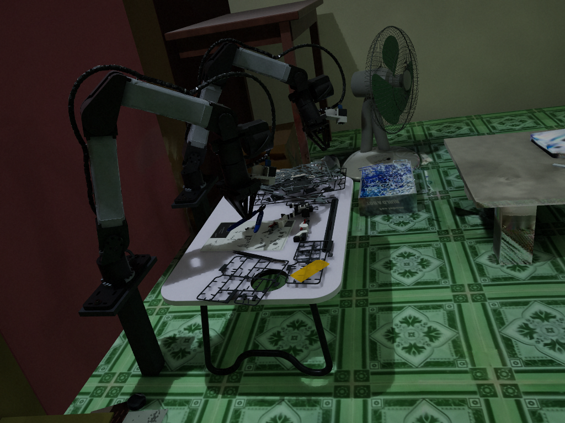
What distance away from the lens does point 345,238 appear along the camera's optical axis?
1.06m

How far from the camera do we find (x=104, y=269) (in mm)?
997

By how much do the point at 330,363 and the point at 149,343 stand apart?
0.44 m

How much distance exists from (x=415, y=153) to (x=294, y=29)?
31.06 inches

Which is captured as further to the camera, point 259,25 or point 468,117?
point 468,117

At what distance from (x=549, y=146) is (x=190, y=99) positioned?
3.605 ft

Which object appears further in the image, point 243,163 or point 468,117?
point 468,117

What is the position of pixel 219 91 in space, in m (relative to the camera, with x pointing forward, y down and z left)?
(1.358, -0.357, 0.187)

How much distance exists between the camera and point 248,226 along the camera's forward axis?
119.6 cm

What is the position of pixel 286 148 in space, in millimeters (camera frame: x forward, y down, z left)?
(1910, -261, -15)

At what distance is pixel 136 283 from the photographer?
1037 millimetres

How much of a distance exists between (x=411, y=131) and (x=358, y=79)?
2.024 ft

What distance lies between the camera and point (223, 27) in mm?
1638

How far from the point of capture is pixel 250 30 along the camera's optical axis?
1.66 metres

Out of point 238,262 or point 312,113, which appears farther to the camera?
point 312,113

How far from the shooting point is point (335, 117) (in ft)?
4.83

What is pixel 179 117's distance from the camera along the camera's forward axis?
94.9cm
